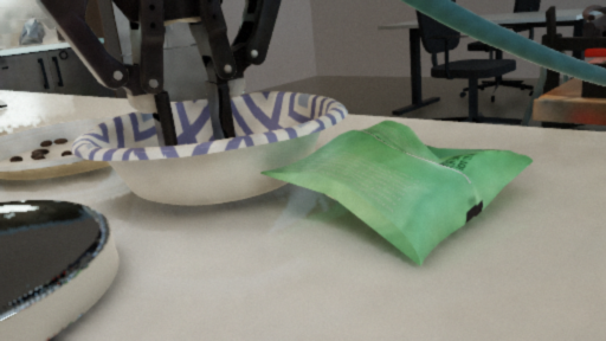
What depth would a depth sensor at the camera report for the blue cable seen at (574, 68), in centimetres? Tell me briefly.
I'd estimate 23.7 cm.
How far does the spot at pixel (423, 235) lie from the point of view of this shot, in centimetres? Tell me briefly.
The spot at pixel (423, 235) sits about 19.3 cm away.
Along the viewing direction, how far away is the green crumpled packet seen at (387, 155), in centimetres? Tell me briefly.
The green crumpled packet seen at (387, 155) sits about 23.1 cm away.
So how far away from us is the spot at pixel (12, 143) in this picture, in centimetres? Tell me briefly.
It's roughly 42.1 cm from the lens.
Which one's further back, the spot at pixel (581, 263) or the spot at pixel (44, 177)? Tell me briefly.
Probably the spot at pixel (44, 177).
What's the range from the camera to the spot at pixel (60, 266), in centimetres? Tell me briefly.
Close to 17.5 cm.
